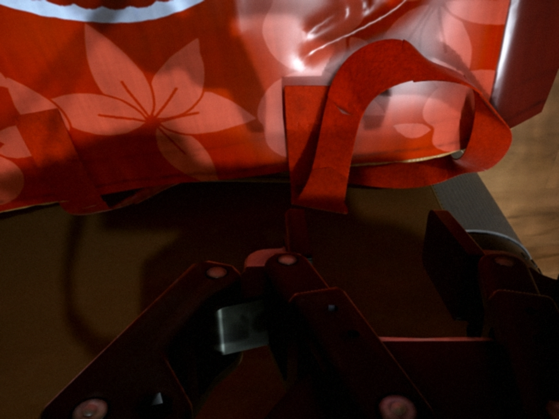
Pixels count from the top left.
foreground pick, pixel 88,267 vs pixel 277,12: pixel 277,12
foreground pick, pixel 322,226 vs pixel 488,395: pixel 488,395
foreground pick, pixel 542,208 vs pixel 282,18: pixel 282,18
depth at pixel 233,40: 18 centimetres
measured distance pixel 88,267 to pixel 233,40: 15 centimetres
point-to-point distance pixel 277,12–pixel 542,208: 91 centimetres
